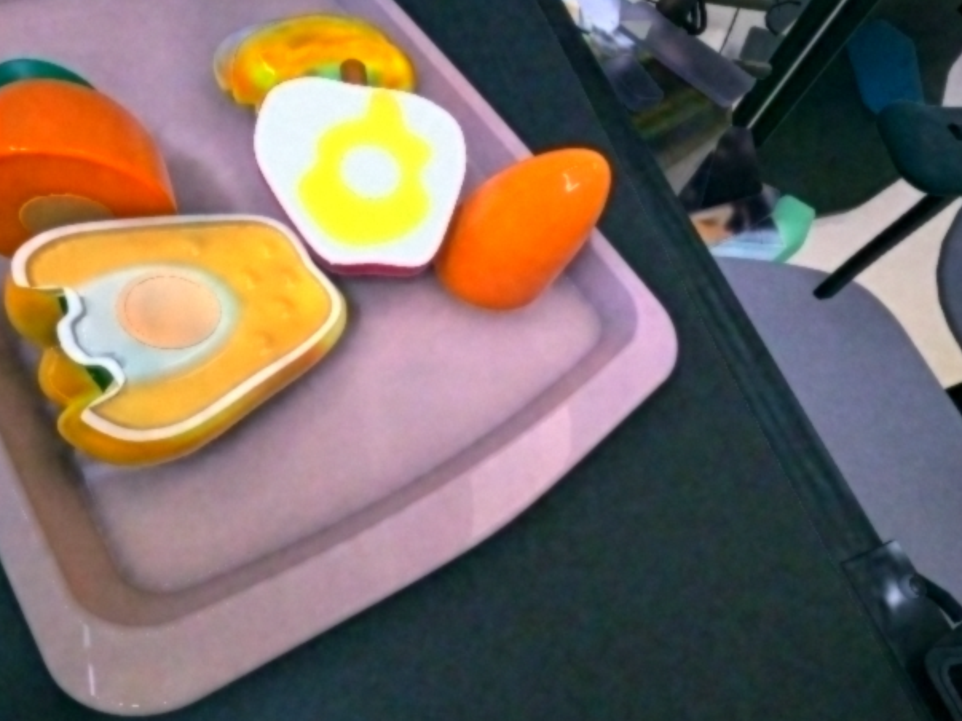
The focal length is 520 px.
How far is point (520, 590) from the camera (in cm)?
11.3
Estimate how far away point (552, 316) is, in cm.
14.5
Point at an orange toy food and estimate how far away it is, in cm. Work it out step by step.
Pixel: (174, 326)
Opposite edges: (136, 218), (229, 427)
Size in pixels = sqrt((229 - 136)**2 + (427 - 218)**2) = 229 px
Actual size ~ 4.7 cm
Depth = focal length * actual size / size in pixels = 520 * 4.7 / 229 = 10.7 cm
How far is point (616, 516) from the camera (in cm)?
12.5
